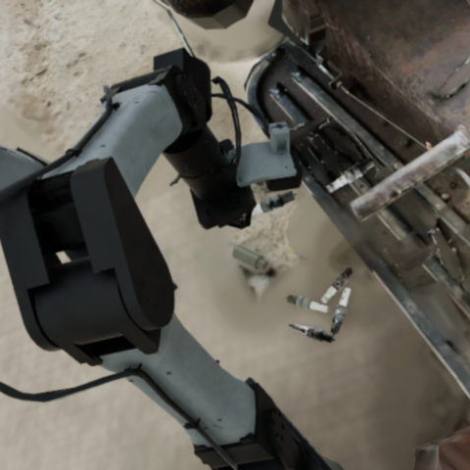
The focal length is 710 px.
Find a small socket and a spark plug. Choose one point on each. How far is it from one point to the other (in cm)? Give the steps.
Small socket: pixel (251, 258), depth ≈ 119.2 cm
Spark plug: pixel (277, 204), depth ≈ 89.5 cm
Gap across the image ≈ 9.4 cm
Depth gap = 119.2 − 89.5 = 29.7 cm
Straight-line distance = √(gap across the image² + depth gap²) = √(9.4² + 29.7²) = 31.2 cm
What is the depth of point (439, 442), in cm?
95.8
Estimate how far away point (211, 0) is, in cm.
93.0
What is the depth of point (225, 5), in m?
0.933
